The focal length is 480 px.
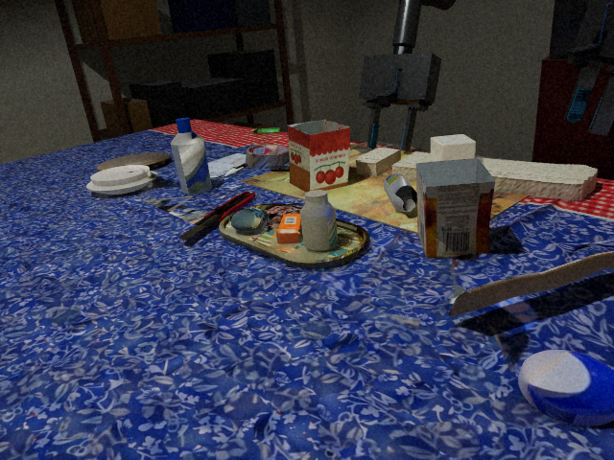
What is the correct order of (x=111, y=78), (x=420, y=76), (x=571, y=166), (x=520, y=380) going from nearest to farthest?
(x=520, y=380) < (x=571, y=166) < (x=420, y=76) < (x=111, y=78)

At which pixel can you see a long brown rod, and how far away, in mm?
(541, 285), 441 mm

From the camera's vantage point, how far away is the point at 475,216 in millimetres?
548

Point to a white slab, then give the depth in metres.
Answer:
(518,182), 0.726 metres

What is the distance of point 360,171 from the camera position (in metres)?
0.894

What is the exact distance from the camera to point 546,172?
29.02 inches

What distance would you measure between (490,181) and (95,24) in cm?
200.2

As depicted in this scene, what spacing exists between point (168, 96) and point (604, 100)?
211.4 centimetres

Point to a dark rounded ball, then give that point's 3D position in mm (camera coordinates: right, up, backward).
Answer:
(255, 219), at (-72, 14, -669)

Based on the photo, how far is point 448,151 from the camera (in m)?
0.780

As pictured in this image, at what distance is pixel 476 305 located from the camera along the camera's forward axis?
43.3 centimetres

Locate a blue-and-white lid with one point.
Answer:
(588, 381)

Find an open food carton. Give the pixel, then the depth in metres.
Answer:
[445, 203], 0.537 metres

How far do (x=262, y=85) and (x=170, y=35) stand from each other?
2.041 feet

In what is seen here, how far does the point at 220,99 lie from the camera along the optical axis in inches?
99.44

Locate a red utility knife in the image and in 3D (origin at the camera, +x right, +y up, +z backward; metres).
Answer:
(247, 196), at (-0.101, 0.057, -0.821)

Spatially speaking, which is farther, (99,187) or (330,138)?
(99,187)

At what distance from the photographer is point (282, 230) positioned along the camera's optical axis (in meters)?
0.638

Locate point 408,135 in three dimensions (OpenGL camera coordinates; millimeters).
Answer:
(193, 180, -909)

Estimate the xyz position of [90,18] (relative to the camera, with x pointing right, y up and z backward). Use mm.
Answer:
(-966, 944, -2134)

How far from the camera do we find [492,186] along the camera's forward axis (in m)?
0.521

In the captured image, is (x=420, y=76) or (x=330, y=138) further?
(x=420, y=76)

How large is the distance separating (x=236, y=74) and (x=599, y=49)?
89.27 inches
